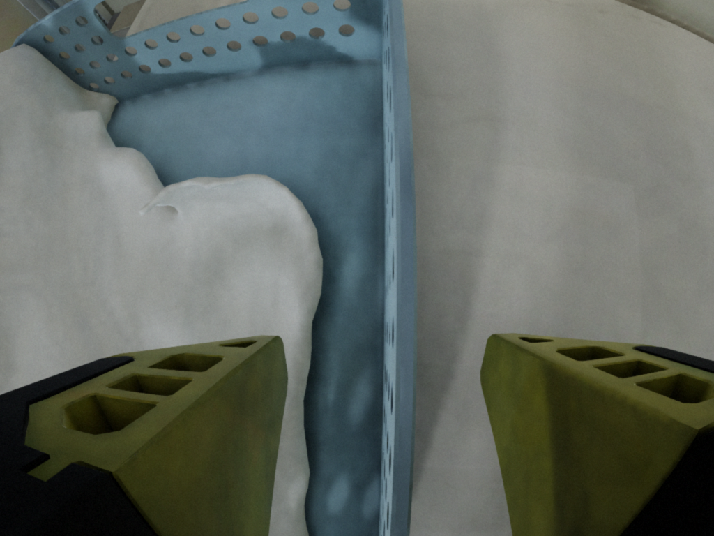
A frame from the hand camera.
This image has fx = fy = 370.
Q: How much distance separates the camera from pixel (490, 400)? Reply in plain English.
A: It's 78mm away.
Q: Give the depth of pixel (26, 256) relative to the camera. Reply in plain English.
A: 113mm.
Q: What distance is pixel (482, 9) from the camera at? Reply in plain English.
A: 177mm.
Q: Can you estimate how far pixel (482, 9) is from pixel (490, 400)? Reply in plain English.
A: Just about 218mm.
